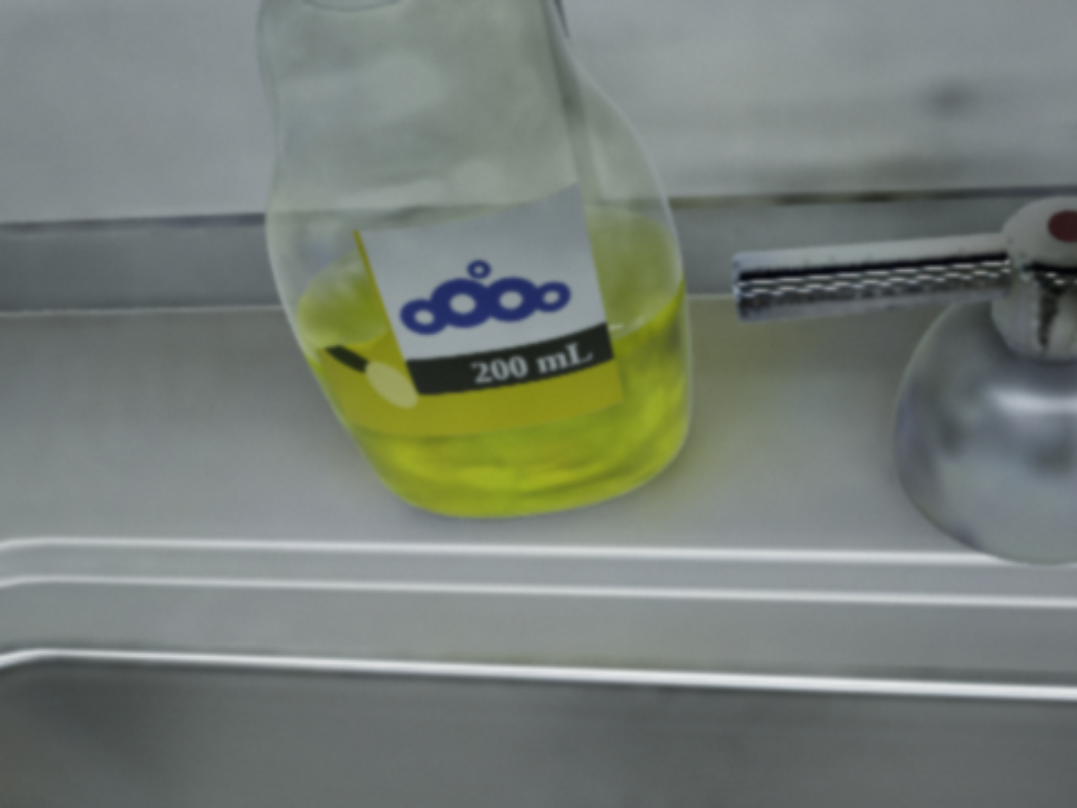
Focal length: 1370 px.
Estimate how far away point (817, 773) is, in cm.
29.8
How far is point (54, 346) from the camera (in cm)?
36.1
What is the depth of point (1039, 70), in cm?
30.6
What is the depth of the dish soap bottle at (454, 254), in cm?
24.9
